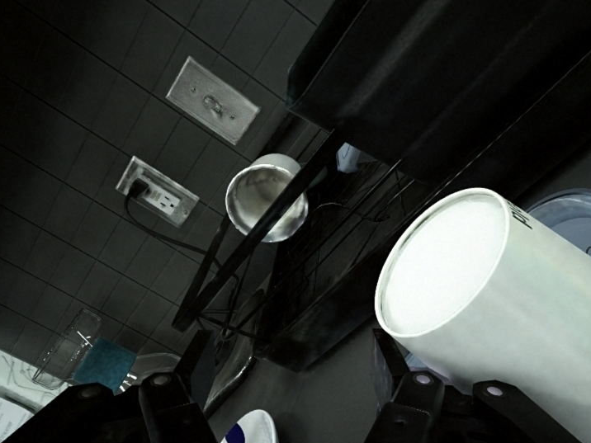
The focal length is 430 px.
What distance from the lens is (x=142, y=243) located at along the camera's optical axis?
67.3 cm

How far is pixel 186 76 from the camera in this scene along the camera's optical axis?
545mm

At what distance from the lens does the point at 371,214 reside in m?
0.432

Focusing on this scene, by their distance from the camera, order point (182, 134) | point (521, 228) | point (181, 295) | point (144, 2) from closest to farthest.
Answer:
1. point (521, 228)
2. point (144, 2)
3. point (182, 134)
4. point (181, 295)

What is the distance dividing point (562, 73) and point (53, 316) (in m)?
0.817

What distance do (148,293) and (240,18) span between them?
17.99 inches

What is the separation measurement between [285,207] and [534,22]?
161 millimetres

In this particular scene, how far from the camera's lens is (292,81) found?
255 mm

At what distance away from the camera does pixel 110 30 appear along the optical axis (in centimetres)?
53.0

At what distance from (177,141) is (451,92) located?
44.7 cm

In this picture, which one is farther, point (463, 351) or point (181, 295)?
point (181, 295)

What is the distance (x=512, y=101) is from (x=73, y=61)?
21.11 inches

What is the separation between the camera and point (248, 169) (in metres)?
0.452

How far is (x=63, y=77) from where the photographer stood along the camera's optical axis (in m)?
0.560

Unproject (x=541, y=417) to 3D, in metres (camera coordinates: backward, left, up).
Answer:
(-0.107, -0.062, -0.049)

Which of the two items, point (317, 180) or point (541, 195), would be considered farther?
point (317, 180)

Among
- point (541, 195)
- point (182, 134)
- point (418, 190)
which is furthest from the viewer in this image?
point (182, 134)

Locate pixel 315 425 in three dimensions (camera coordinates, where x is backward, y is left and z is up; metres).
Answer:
(-0.323, -0.015, -0.154)

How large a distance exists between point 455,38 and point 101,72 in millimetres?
494

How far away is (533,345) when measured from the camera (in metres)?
0.118

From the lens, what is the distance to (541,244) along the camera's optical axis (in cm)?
12.2

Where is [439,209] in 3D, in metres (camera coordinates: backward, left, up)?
(-0.162, -0.055, 0.005)
